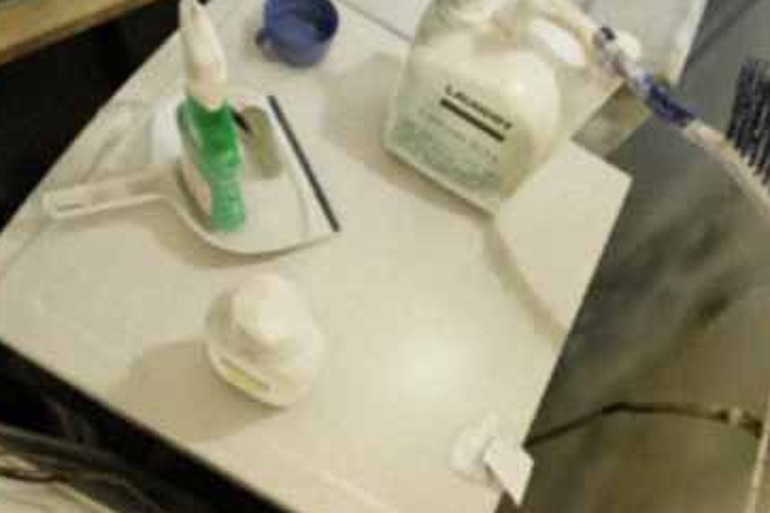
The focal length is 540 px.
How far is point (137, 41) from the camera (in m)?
1.944
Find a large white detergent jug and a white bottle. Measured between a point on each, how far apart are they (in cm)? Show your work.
Large white detergent jug: at (481, 84), depth ≈ 60.0 cm
White bottle: at (292, 375), depth ≈ 51.5 cm
Difference across the image ≈ 37.3 cm
Depth difference = 60.0 - 51.5 = 8.5 cm
Total distance = √(difference across the image² + depth difference²) = √(37.3² + 8.5²) = 38.3 cm
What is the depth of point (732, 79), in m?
1.311
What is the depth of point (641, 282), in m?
1.239
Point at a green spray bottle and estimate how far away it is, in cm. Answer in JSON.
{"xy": [220, 205], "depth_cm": 65.2}
